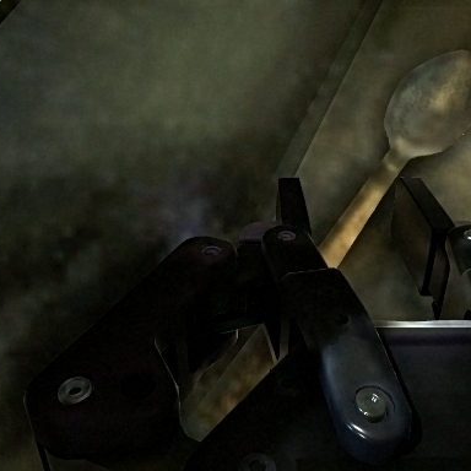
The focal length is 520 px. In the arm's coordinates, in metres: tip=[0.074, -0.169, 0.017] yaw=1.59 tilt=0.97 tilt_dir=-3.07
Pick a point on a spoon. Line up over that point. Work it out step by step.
Spoon: at (436, 114)
Spot straight below the gripper: (341, 222)
Gap right in the picture ≈ 0.040 m
Gap up in the picture ≈ 0.043 m
Picture right, in the arm's axes = (cos(yaw), sin(yaw)) = (cos(1.59), sin(1.59)) = (-0.019, 1.000)
Picture up, in the arm's axes = (-sin(yaw), cos(yaw)) = (-1.000, -0.019)
Move = gap right × picture right + gap up × picture up = 0.040 × (-0.019, 1.000) + 0.043 × (-1.000, -0.019) = (-0.044, 0.039) m
Target = tip + move = (0.074, -0.169) + (-0.044, 0.039) = (0.030, -0.130) m
Distance to move = √((-0.044)² + 0.039²) = 0.059 m
Lined up before moving (within 0.02 m)? 0.059 ≥ 0.02, so no
